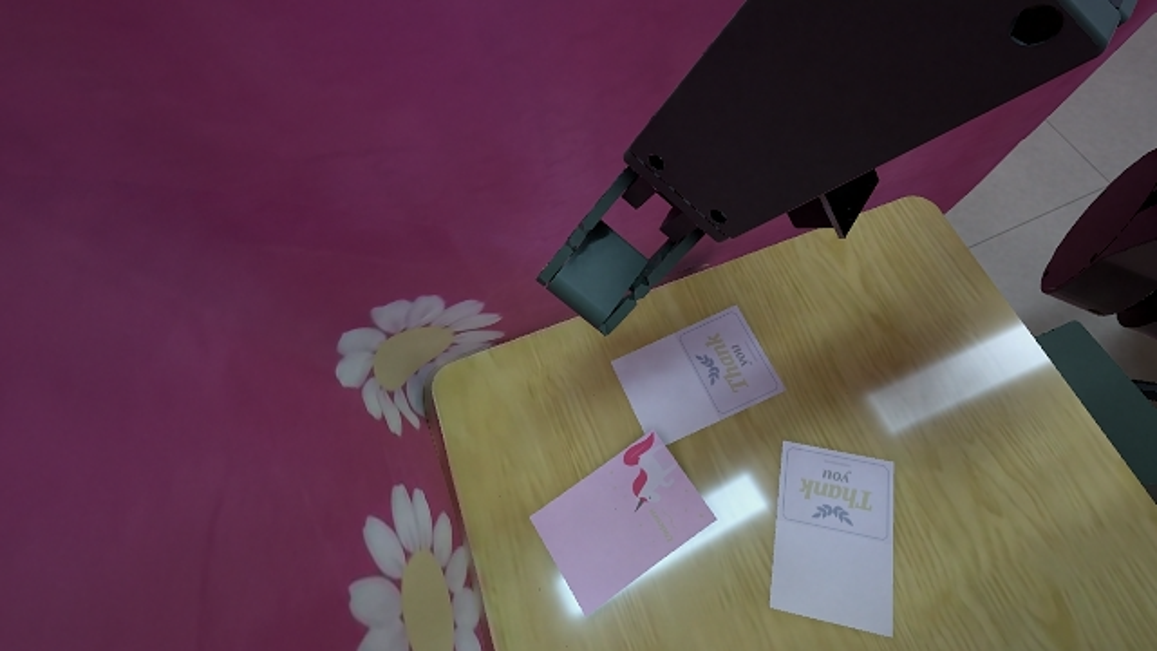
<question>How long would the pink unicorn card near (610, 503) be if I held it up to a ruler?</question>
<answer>14.0 centimeters</answer>
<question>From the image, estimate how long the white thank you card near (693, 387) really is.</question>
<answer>14.0 centimeters</answer>
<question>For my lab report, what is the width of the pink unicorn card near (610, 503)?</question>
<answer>9.4 centimeters</answer>
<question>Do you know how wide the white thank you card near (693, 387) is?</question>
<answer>9.5 centimeters</answer>
